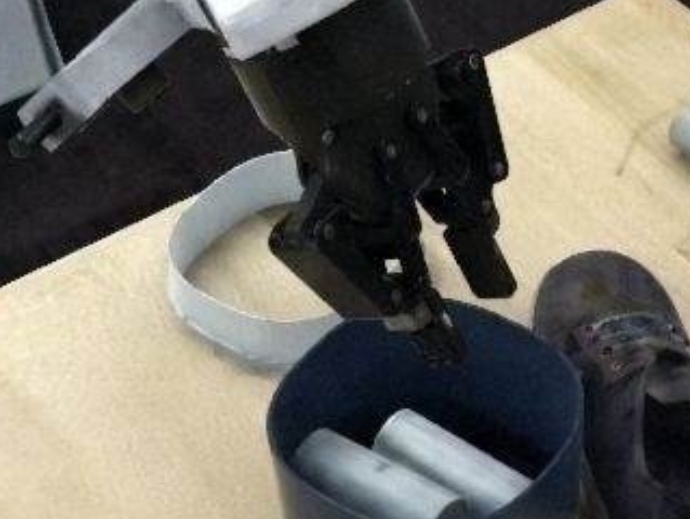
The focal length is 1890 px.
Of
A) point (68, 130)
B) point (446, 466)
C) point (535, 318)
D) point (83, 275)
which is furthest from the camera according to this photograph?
point (83, 275)

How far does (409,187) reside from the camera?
76.9 cm

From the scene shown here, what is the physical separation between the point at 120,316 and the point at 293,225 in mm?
325

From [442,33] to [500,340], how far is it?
1.779 meters

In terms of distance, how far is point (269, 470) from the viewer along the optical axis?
0.956m

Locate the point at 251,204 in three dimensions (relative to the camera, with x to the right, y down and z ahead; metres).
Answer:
(-0.054, -0.032, 1.095)

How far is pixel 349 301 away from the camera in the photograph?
76.3 centimetres

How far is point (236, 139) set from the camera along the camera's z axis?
250.9 centimetres

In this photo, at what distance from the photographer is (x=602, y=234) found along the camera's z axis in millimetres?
1064

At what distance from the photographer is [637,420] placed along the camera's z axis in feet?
2.857

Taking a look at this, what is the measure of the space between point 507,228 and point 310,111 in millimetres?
356

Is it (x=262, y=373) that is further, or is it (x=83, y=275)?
(x=83, y=275)

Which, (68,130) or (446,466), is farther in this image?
(446,466)

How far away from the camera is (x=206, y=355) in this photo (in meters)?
1.019

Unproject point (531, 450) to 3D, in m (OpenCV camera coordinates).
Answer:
(0.093, 0.095, 0.935)

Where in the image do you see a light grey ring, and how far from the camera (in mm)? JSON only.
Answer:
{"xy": [239, 338], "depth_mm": 999}

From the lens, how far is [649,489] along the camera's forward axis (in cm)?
83.3

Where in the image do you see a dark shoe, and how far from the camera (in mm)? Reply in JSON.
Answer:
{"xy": [669, 457], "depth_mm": 916}

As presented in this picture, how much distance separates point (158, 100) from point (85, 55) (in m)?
1.839
